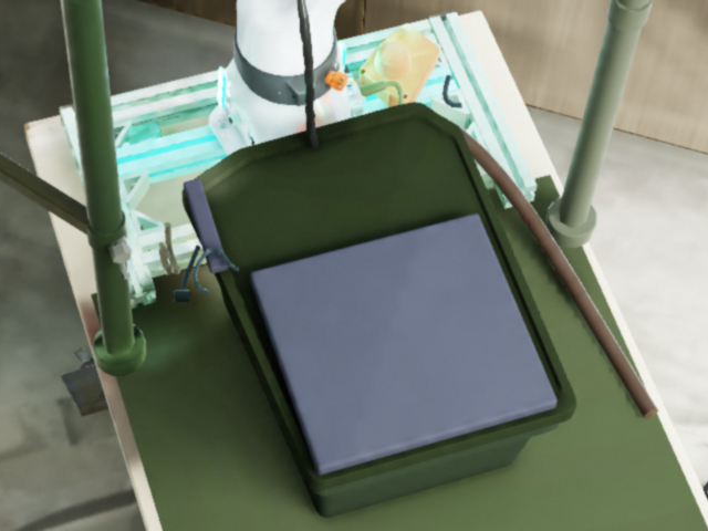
Say which is nearer to the lens: point x=176, y=147 or the flat rectangular slab at x=430, y=333.
the flat rectangular slab at x=430, y=333

what is distance of the thick cord at x=535, y=228 to the camera
[meters]
approx. 2.35 m

Camera distance of point x=290, y=519? [meters]
approx. 2.19 m

What's the straight distance from point x=176, y=147 over to point x=289, y=492? [meters]
approx. 0.46 m

